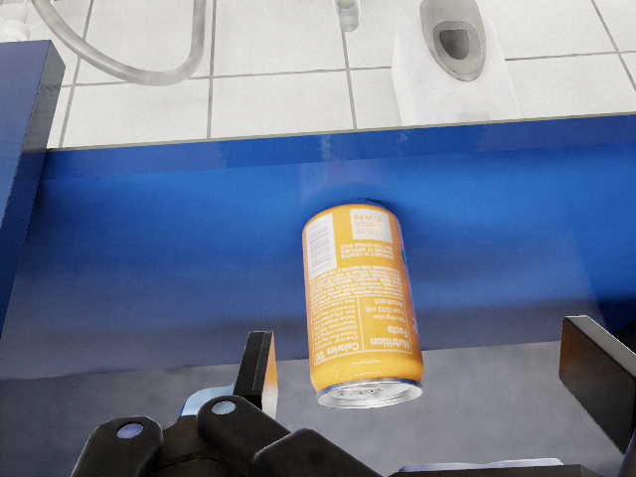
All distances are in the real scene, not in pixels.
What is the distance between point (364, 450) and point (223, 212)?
1.042 ft

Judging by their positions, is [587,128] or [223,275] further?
[223,275]

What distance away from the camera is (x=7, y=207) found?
23.3 cm

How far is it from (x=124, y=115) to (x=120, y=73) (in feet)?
0.53

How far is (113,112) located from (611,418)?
2.475 feet

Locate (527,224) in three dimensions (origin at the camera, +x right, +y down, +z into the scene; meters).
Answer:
(0.132, -0.009, 0.337)

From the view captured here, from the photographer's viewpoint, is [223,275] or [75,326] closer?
[223,275]

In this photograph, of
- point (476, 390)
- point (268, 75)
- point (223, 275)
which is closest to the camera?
point (223, 275)

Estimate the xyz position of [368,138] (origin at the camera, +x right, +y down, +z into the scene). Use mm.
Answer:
(26, -52, 275)

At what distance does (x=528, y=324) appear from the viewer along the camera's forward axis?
1.661 feet

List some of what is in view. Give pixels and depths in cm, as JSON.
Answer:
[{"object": "orange soda can", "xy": [365, 270], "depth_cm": 27.1}, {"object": "faucet spout", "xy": [196, 52], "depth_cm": 69.1}, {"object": "dispenser", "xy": [449, 24], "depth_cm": 67.0}]

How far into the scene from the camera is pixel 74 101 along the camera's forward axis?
76.7 centimetres

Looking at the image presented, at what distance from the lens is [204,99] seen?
764 mm

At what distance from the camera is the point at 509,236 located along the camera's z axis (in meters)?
0.35

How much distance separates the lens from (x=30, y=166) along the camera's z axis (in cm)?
25.4

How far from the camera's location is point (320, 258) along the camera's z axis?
28.4 cm

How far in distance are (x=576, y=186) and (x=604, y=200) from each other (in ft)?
0.10

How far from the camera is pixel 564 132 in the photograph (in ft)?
0.90
